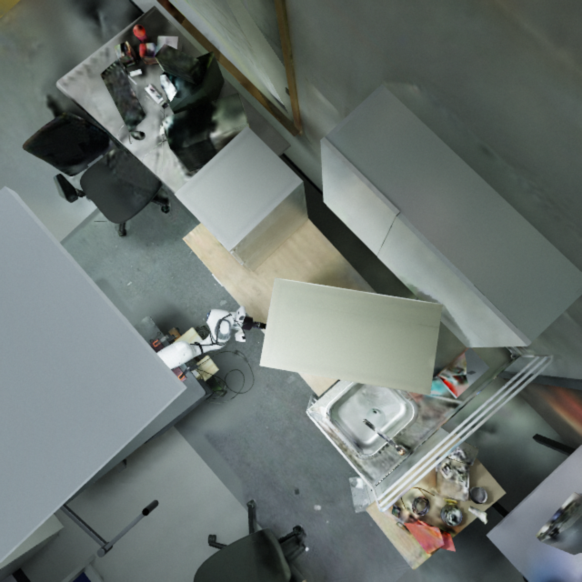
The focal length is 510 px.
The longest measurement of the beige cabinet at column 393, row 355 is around 0.71 m.
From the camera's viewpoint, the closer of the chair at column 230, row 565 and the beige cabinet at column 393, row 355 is the beige cabinet.
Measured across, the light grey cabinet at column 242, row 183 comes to 0.47 m.
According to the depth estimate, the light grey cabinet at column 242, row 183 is 2.35 m from the camera.
